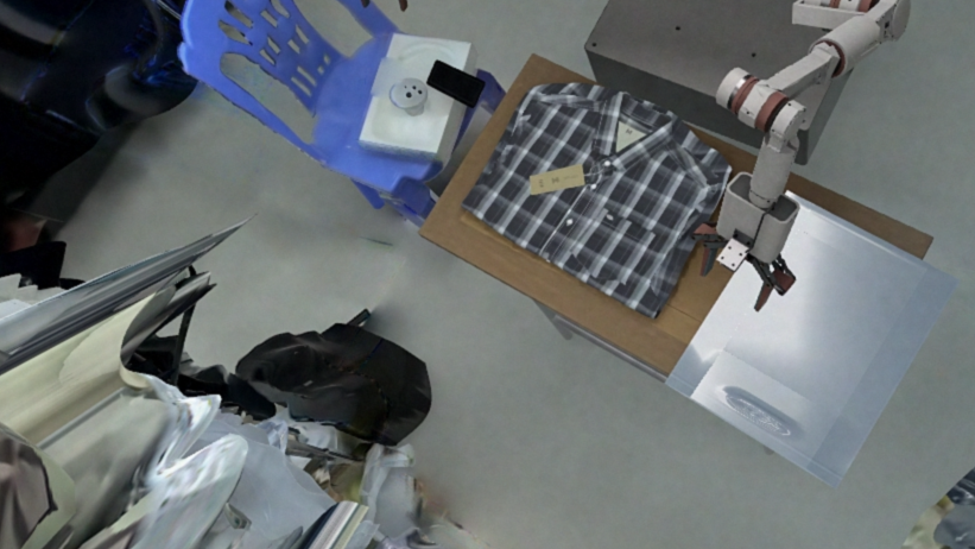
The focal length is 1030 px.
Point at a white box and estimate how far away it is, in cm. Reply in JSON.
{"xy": [400, 49], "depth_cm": 240.4}
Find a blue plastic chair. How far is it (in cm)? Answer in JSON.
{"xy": [353, 77], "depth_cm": 249.6}
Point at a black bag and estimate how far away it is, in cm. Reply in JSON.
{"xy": [381, 373], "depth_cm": 239.8}
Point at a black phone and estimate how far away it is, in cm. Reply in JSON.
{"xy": [463, 87], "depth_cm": 232.7}
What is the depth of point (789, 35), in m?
2.305
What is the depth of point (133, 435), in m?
1.295
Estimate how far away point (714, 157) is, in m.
1.822
